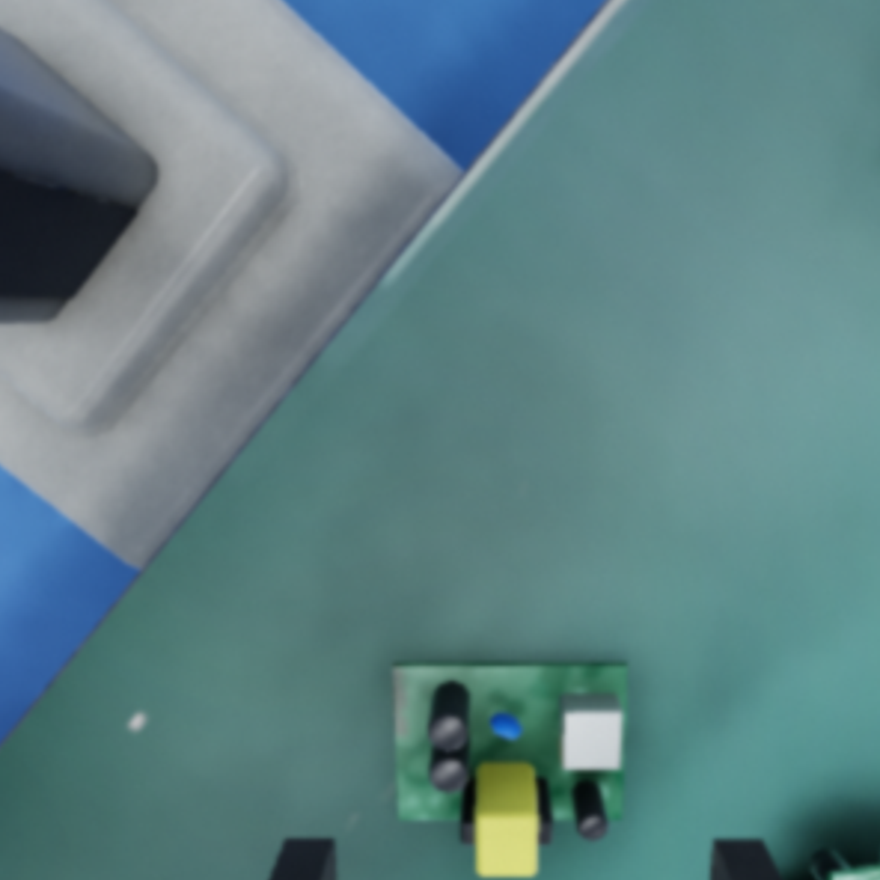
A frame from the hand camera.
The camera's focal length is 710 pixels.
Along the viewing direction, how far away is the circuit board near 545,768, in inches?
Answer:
The depth is 6 inches.
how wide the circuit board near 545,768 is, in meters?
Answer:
0.05 meters or so.
